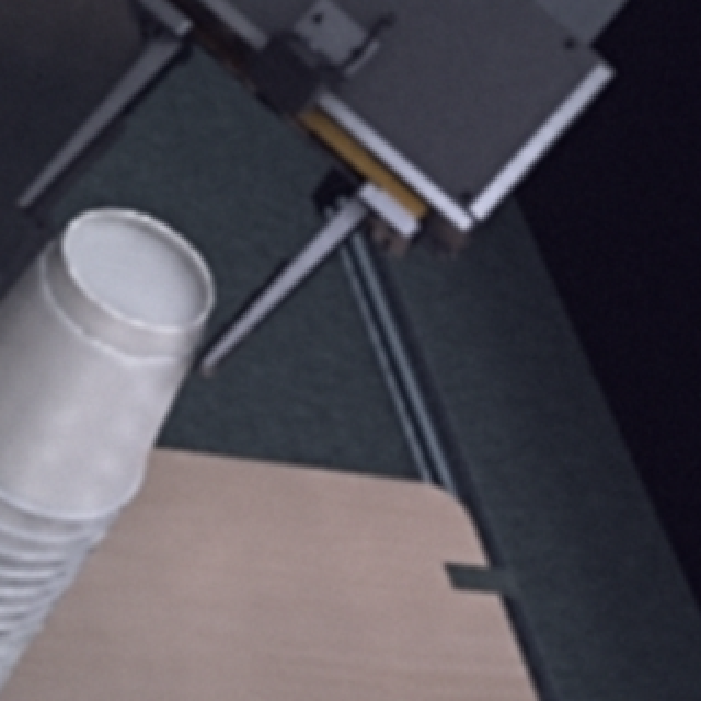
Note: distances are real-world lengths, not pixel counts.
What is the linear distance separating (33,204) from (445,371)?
77.15 inches

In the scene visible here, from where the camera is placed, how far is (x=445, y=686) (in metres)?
1.101

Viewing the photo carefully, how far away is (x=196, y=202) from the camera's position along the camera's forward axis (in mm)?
2571

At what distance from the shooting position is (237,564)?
107.7 cm

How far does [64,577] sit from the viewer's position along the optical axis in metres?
0.752

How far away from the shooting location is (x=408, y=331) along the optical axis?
2.559 m

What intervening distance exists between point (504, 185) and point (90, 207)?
71.75 inches

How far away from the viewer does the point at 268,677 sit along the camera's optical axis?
1032 mm

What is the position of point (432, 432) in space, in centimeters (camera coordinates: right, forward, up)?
(10.7, 243.8, -10.7)

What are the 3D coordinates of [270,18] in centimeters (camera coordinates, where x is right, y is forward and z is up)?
(-2.8, 67.5, 11.9)

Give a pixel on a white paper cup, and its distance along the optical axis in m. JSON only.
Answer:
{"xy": [38, 393], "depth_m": 0.672}

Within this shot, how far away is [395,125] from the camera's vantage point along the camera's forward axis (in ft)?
2.205

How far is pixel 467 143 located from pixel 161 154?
196.2cm

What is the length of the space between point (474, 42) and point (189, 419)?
1629 millimetres

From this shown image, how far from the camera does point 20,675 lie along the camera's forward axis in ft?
3.104
